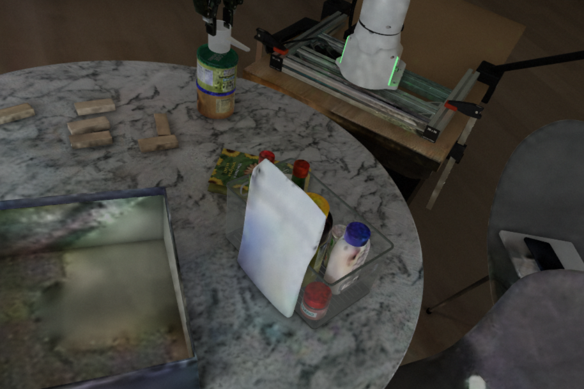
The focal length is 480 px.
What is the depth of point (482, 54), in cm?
166.4
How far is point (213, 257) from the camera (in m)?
0.827
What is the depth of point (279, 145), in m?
1.065
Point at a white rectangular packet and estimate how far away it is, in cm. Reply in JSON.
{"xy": [270, 234], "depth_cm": 70.9}
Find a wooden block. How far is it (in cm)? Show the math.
Position in the image: (150, 146)
Edges: (138, 146), (177, 140)
Size in the image = sqrt((177 - 138)**2 + (146 - 140)**2) = 39 px
True size ~ 7.7 cm
Distance from the camera = focal length * true size / size in the image = 480 * 7.7 / 39 = 94.8 cm
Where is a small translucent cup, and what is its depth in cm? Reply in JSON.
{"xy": [223, 43], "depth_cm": 97.0}
